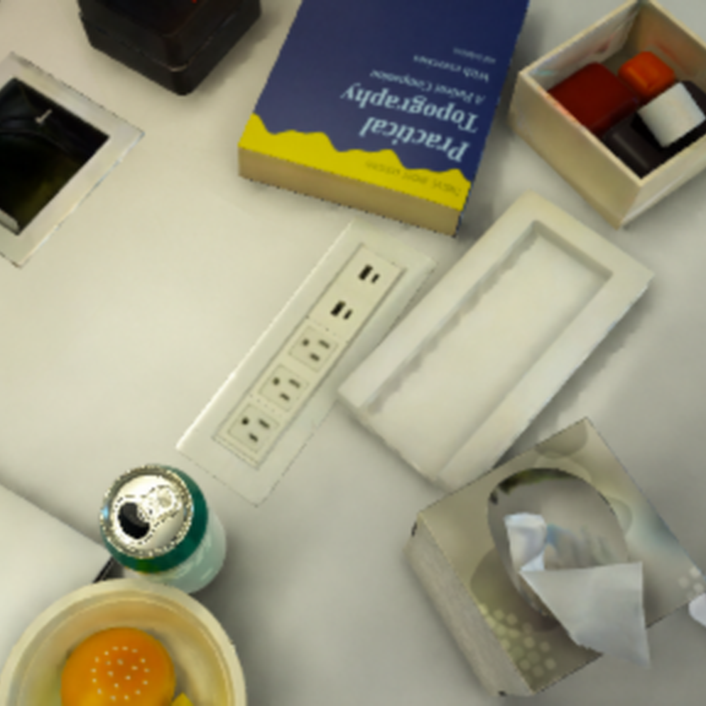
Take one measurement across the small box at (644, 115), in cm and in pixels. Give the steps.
True span ≈ 14.5 cm
Edge pixels: (568, 39), (700, 171)
Span in pixels = sqrt((700 - 568)^2 + (171 - 39)^2) = 187 px
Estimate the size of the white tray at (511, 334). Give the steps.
True span ≈ 22.3 cm
Edge pixels: (394, 451), (588, 228)
Span in pixels = sqrt((588 - 394)^2 + (451 - 228)^2) = 296 px
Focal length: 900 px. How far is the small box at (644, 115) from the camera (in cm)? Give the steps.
Distance from the camera = focal length * true span / span in pixels = 900 * 14.5 / 187 = 69.8 cm
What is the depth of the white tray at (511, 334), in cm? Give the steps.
Distance from the camera = focal length * true span / span in pixels = 900 * 22.3 / 296 = 67.8 cm
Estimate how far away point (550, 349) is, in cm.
63.5
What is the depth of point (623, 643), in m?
0.444
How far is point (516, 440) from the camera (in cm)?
64.1
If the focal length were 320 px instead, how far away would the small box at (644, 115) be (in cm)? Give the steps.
Distance from the camera = focal length * true span / span in pixels = 320 * 14.5 / 187 = 24.8 cm
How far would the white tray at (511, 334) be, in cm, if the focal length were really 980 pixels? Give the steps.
Distance from the camera = focal length * true span / span in pixels = 980 * 22.3 / 296 = 73.8 cm
